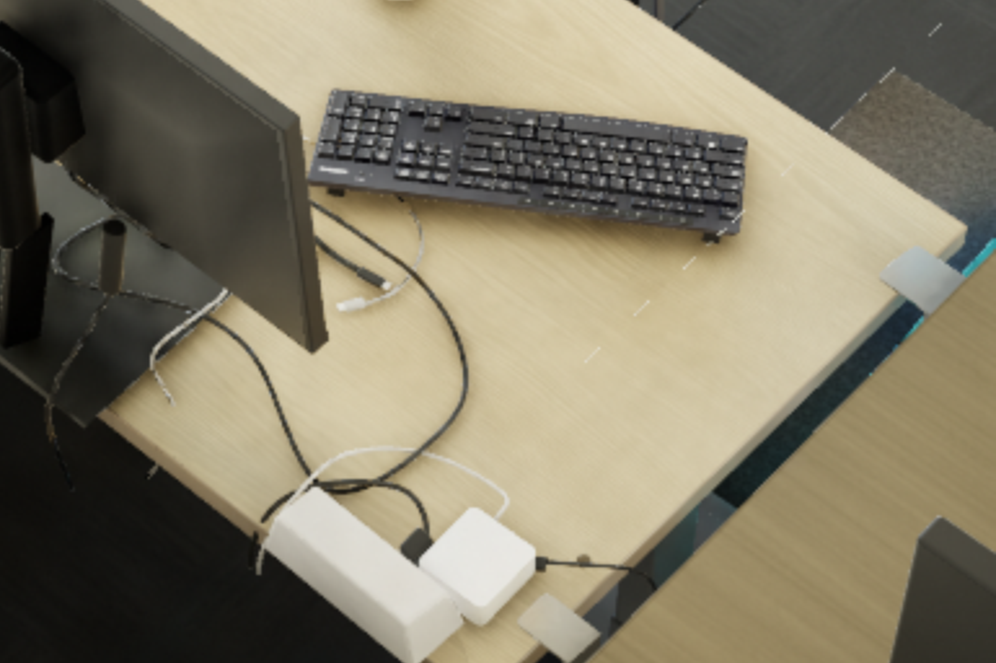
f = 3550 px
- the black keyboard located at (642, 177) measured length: 0.43 meters.
